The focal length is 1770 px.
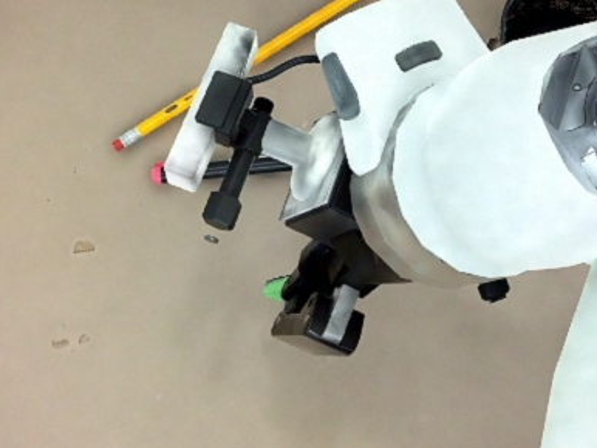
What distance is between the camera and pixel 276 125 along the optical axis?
2.638 ft

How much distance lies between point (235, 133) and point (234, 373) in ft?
0.933

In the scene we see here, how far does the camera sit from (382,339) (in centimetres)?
105.1

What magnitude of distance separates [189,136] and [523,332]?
13.27 inches

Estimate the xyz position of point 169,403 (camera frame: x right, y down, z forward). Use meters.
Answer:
(-0.076, 0.106, 1.046)

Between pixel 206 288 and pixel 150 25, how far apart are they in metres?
0.166

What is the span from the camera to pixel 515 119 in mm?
638

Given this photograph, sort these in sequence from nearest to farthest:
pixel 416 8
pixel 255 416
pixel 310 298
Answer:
pixel 416 8 < pixel 310 298 < pixel 255 416

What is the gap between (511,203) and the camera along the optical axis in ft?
2.139

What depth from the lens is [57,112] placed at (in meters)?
1.077

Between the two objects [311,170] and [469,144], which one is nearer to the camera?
[469,144]

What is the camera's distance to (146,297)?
105.7 centimetres

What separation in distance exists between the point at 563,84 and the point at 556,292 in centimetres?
43.5

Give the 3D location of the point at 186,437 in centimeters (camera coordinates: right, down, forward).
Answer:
(-6.6, 12.6, 104.3)

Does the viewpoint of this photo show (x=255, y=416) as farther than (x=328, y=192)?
Yes

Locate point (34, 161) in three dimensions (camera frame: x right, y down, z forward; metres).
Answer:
(-0.159, -0.038, 1.072)

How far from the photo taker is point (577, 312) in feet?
2.335

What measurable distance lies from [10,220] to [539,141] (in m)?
0.508

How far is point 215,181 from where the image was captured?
106.9 cm

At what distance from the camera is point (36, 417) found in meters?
1.046

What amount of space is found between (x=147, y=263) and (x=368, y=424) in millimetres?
163

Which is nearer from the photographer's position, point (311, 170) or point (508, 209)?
point (508, 209)

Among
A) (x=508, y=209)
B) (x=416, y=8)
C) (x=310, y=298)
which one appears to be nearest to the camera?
(x=508, y=209)
